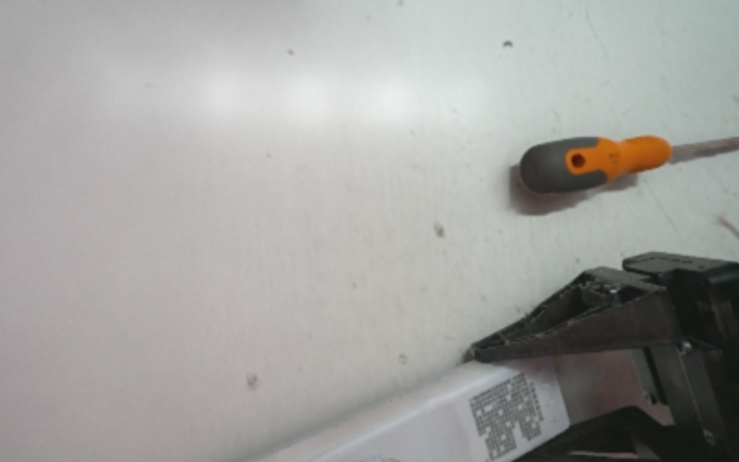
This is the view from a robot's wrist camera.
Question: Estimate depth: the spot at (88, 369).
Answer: about 6.0 in

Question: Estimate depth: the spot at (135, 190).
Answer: about 6.6 in

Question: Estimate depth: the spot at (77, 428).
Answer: about 5.8 in

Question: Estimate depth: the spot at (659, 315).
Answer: about 7.5 in

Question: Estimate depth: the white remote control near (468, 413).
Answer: about 8.0 in

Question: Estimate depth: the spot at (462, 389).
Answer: about 8.1 in

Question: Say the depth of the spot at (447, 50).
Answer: about 9.8 in

